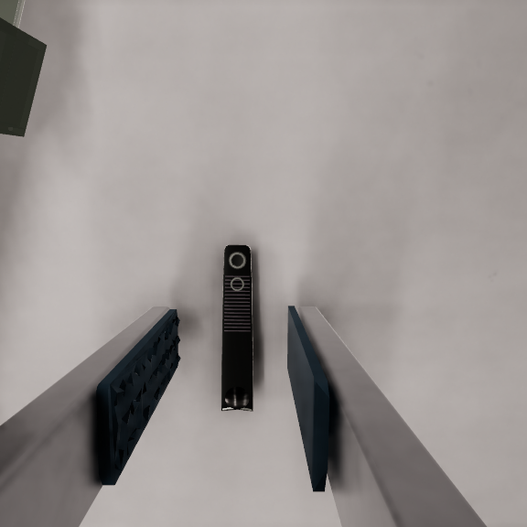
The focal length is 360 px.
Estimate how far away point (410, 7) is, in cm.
10.1
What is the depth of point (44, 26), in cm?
10.2
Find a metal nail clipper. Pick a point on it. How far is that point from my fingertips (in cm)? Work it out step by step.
Where the fingertips would meet: at (234, 337), depth ≈ 11.3 cm
Metal nail clipper: at (242, 333), depth ≈ 11.5 cm
Ahead = object depth - fingertip depth = 11.5 - 11.3 = 0.2 cm
Right of the fingertips ≈ 0.3 cm
Down from the fingertips ≈ -0.1 cm
Distance = √(ahead² + right² + down²) = √(0.2² + 0.3² + (-0.1)²) = 0.4 cm
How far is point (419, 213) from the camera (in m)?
0.115
